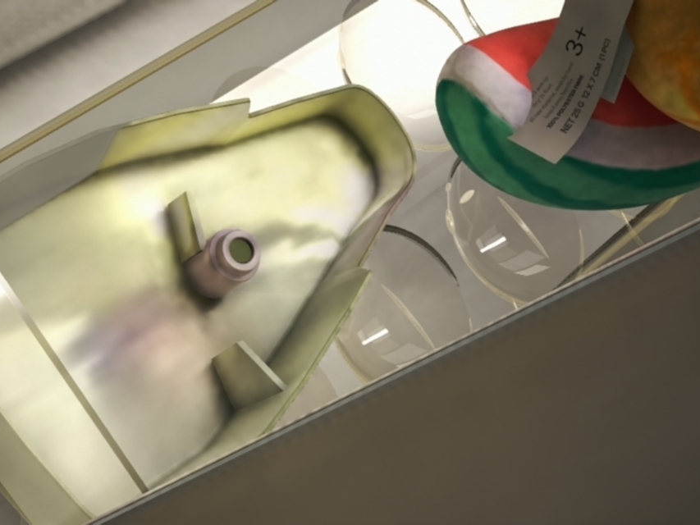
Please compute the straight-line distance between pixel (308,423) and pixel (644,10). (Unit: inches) ~10.7 in
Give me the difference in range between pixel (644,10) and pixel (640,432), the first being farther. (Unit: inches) ~11.1 in
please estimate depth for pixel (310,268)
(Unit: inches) ~20.8 in
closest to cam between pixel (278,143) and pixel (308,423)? pixel (308,423)
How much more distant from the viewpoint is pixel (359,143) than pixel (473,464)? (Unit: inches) ~11.7 in
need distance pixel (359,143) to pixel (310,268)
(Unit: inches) ~1.6 in
